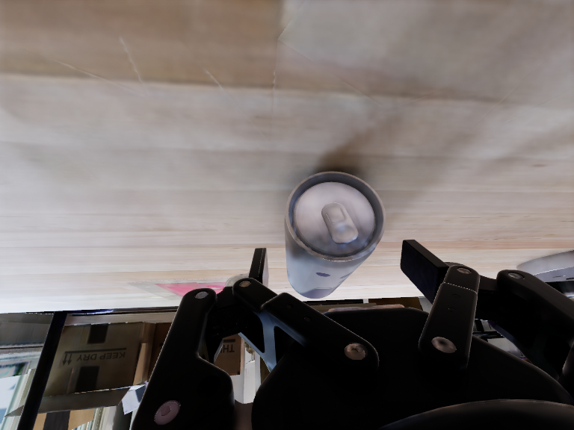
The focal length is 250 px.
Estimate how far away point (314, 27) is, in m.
0.073
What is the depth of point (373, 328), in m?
0.085
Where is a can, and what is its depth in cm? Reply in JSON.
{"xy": [332, 239], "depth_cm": 12.1}
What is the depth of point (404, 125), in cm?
11.0
